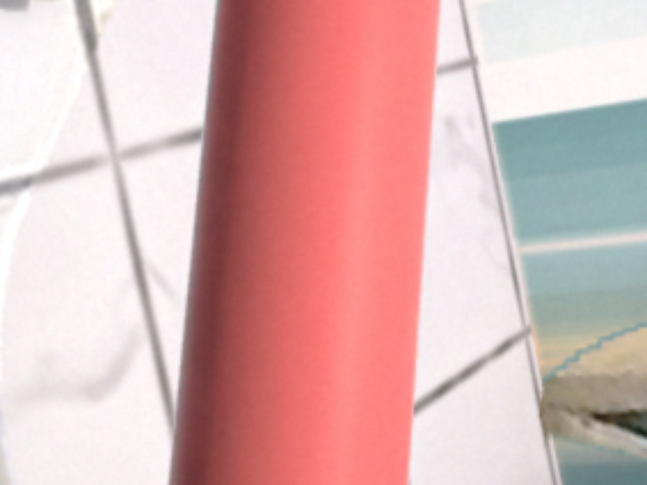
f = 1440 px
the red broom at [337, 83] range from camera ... 144 mm
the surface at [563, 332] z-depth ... 784 mm
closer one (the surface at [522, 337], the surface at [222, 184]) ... the surface at [222, 184]
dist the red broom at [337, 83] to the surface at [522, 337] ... 652 mm
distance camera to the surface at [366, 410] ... 142 mm
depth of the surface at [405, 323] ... 146 mm
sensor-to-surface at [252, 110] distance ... 144 mm
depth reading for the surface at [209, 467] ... 140 mm
